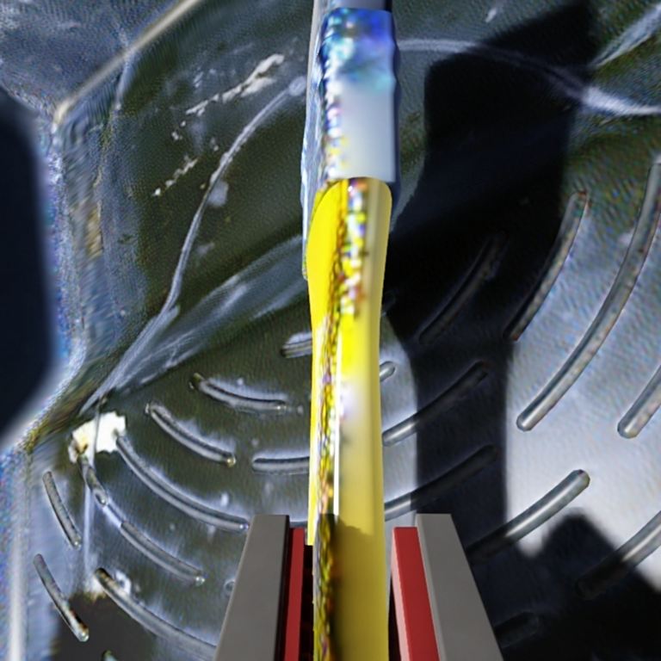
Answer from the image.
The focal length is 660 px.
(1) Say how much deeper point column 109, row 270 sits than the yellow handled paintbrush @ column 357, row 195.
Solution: 5.5in
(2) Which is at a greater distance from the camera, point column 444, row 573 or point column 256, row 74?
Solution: point column 256, row 74
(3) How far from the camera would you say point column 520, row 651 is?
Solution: 4.2in
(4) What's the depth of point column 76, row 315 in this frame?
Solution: 9.1in
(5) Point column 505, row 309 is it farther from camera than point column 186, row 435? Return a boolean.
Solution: false
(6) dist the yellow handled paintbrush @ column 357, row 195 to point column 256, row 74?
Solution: 5.6in
